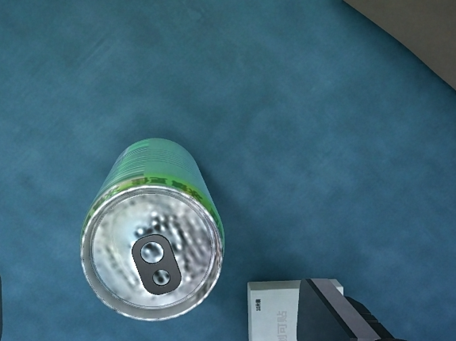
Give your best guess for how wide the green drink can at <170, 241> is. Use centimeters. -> About 5.6 cm.
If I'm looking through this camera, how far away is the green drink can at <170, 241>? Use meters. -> Approximately 0.192 m.
